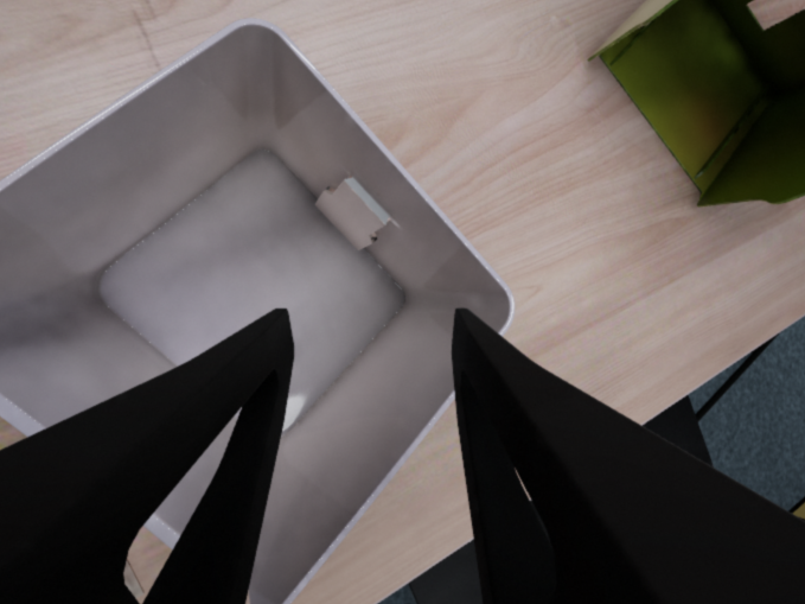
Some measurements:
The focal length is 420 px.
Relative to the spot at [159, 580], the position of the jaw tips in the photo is higher.
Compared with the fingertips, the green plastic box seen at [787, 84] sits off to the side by 12.8 inches to the right.
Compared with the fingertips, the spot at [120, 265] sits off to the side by 5.1 inches to the left.
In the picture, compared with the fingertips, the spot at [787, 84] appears higher.
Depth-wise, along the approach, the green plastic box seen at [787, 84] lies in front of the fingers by 11.5 inches.
